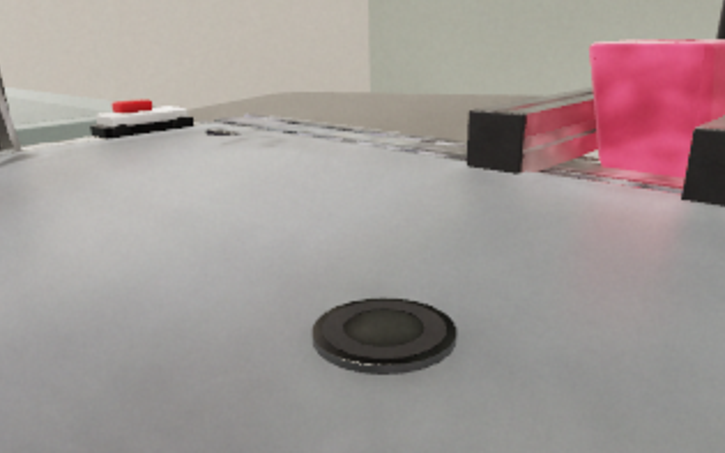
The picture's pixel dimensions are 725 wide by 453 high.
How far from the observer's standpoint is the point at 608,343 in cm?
13.3

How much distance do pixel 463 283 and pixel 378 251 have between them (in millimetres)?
36

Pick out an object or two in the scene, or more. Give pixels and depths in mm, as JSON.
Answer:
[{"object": "small round disc", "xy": [429, 336], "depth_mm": 133}]

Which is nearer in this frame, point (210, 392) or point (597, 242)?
point (210, 392)

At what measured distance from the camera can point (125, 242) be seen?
0.207m

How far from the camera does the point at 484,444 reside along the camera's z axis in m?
0.101

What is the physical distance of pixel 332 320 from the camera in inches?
5.57

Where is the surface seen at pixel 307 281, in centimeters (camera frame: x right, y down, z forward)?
(-1.6, 1.6, 17.0)

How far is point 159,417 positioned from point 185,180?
19.9cm

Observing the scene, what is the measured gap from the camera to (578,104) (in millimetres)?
319

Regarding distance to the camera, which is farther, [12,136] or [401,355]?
[12,136]

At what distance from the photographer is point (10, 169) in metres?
0.331

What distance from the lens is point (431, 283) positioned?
16.7cm

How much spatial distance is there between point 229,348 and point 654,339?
0.097 m

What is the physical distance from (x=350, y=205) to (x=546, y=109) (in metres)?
0.119

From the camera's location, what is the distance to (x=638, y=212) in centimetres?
22.5

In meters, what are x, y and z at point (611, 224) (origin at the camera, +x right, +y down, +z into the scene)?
(0.088, 0.000, 0.213)

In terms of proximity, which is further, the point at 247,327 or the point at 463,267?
the point at 463,267
